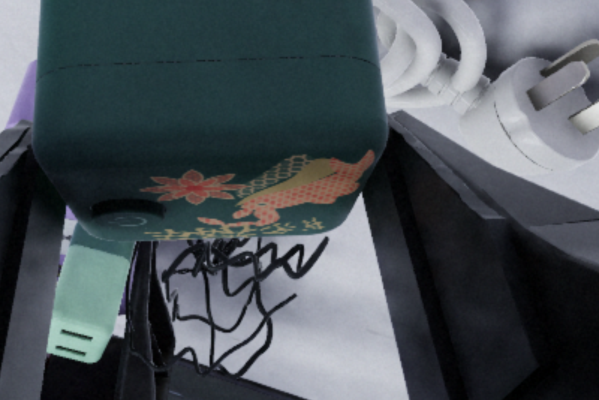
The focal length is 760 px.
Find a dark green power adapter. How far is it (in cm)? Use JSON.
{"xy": [241, 66], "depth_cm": 11.7}
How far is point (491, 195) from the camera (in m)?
0.100
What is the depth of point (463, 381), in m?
0.107
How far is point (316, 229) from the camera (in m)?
0.157
